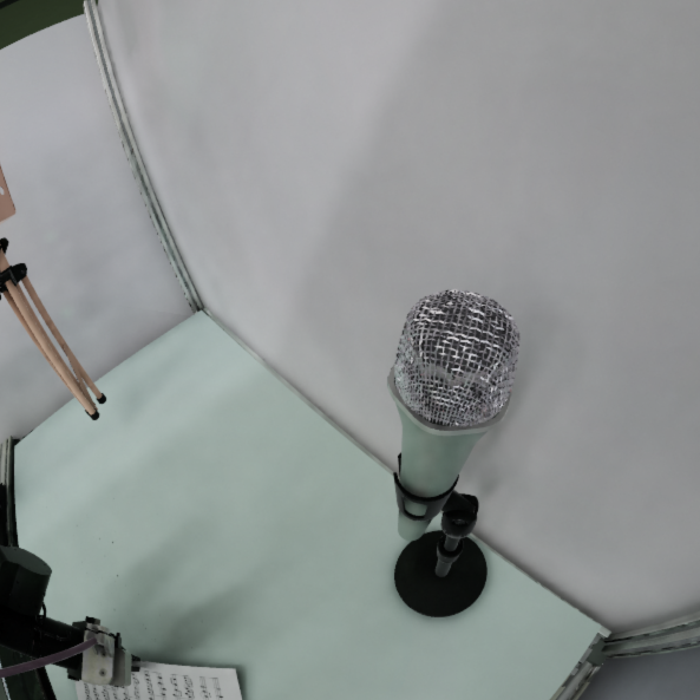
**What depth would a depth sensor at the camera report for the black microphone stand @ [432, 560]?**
0.377 m

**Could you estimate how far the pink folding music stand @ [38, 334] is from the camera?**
0.419 m

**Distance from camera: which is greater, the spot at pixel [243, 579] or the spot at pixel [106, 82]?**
The spot at pixel [106, 82]

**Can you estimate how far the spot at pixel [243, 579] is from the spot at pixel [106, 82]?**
1.038 m

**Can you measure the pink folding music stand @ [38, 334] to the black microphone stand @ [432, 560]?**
0.675 m

